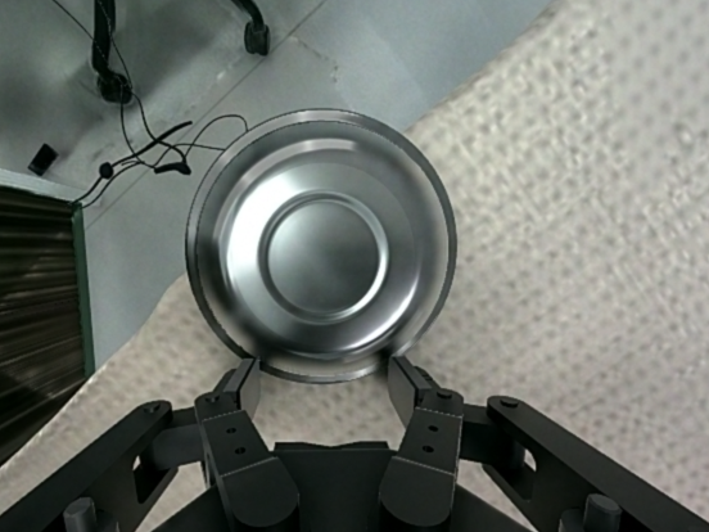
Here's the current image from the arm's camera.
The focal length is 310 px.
[request] Please report the distance between the lens and the point at x=514, y=483. Answer in inches. Number only.
[reply] 3.6
[request] Does the steel bowl @ x=371, y=253 fall at a range of less than 8 in from the camera?
[reply] Yes
[request] Tell me the distance between the camera and the point at x=410, y=296. Answer in inches. Number only.
[reply] 4.2
[request] camera distance: the point at x=621, y=251 less than the office chair @ x=253, y=36?
[reply] Yes
[request] What's the z-distance of the point at x=113, y=95 from the camera, in inches? Number only.
[reply] 28.9
[request] Find the distance between the point at x=678, y=486 and the camera. Answer in inches. Number only.
[reply] 7.1
